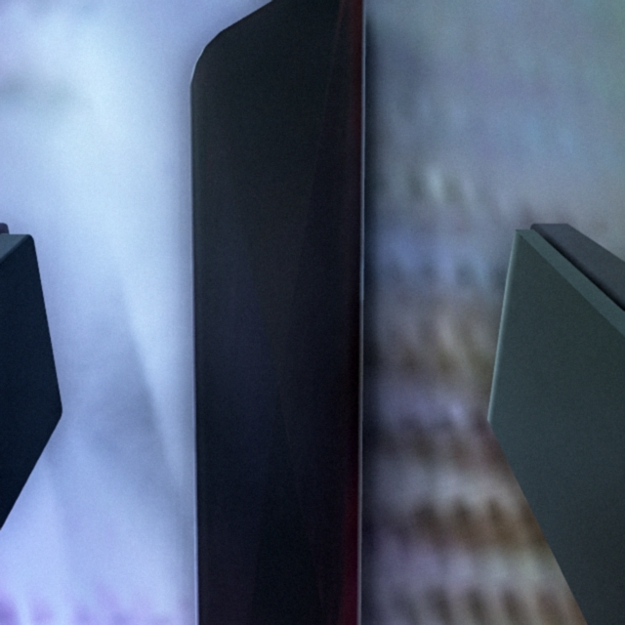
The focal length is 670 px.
**Say how far the thin black slab near (268, 566) is from the spot at pixel (383, 507). Round it. Don't use digits.**
two centimetres

**I'm checking: the spot at pixel (398, 595) further than 5.5 centimetres from the camera? Return a boolean.**
true

**Checking: how far is the spot at pixel (383, 507) from my camera right now? Round it. Don't use digits.**
nine centimetres

**Report the point-to-point distance between the spot at pixel (398, 595) and the spot at pixel (391, 512). Round it. Don't use digits.**
one centimetre

**How far from the camera would you say the thin black slab near (268, 566) is? Round it. Don't use digits.**
seven centimetres

**The spot at pixel (399, 432): less than 6 centimetres from camera? Return a boolean.**
false

**What's the length of the vector from the spot at pixel (399, 432) to the spot at pixel (554, 503)? Round it. Don't use digits.**
three centimetres

